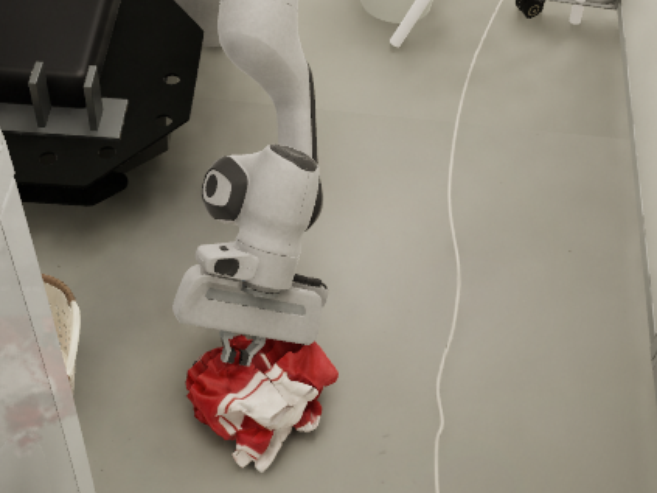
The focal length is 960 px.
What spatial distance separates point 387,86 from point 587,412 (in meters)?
0.757

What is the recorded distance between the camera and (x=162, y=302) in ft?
4.895

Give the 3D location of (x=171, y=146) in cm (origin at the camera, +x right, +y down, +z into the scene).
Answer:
(-27.9, -17.7, 170.9)

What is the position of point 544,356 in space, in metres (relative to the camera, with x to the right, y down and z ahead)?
(0.333, 0.170, 1.478)

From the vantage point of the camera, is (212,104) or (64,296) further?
(212,104)

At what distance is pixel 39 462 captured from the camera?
0.808m

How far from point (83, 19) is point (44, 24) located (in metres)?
0.061

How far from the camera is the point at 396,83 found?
1864mm

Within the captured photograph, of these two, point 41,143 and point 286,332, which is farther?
point 41,143

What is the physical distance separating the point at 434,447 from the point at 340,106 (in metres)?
0.717

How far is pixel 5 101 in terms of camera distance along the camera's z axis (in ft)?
4.923

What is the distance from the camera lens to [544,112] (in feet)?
6.037

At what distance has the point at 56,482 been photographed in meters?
0.882

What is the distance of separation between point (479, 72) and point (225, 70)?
1.640ft

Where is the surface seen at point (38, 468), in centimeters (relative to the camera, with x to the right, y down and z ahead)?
(-24.2, 18.5, 80.5)

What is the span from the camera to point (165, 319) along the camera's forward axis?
1.472m

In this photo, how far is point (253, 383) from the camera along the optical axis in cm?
130.7

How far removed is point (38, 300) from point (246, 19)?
649mm

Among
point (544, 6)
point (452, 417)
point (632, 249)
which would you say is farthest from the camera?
point (544, 6)

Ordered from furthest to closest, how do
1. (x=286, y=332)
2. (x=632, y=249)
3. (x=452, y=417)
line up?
(x=632, y=249) → (x=452, y=417) → (x=286, y=332)

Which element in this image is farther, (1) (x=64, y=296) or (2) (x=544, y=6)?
(2) (x=544, y=6)

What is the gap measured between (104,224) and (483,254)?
0.630m

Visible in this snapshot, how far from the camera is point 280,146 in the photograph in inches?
49.36
